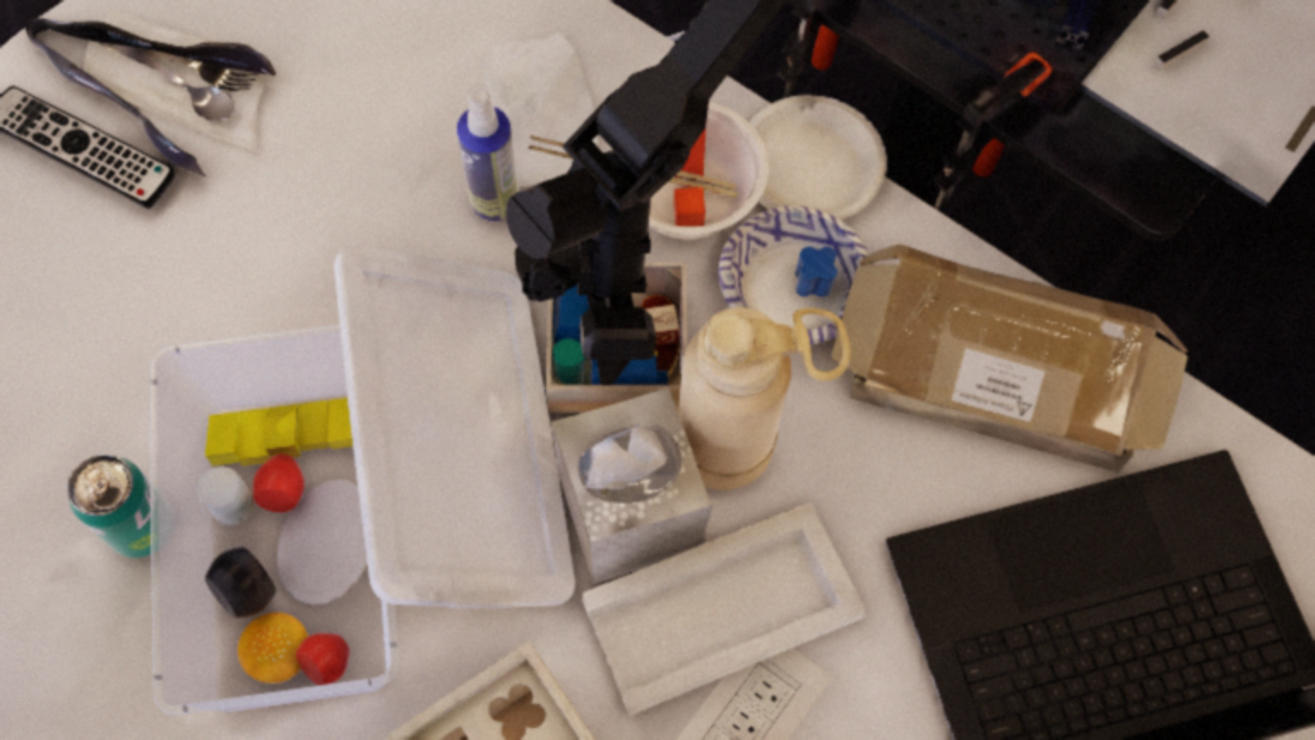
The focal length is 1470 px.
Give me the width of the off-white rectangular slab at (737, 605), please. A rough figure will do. Probably around 0.1 m.
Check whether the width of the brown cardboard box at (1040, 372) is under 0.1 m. no
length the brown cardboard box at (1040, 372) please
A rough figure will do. 0.3 m end to end.
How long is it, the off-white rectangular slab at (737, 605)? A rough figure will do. I'd guess 0.2 m.
